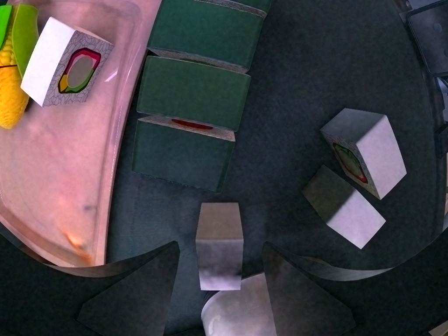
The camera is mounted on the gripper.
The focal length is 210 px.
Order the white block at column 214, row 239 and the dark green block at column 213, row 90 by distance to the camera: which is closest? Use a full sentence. Weighing the white block at column 214, row 239 against the dark green block at column 213, row 90 for camera distance, the nearer is the dark green block.
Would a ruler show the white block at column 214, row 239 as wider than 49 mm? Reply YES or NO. NO
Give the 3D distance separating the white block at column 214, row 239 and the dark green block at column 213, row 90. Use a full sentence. A straight line from the white block at column 214, row 239 to the dark green block at column 213, row 90 would be 61 mm long.
